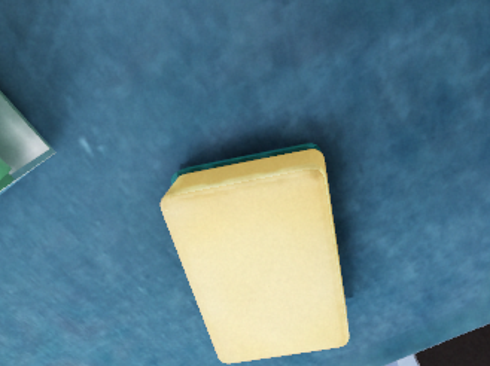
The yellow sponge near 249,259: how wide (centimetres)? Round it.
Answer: about 7 cm
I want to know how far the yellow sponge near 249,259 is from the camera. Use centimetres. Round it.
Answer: about 19 cm
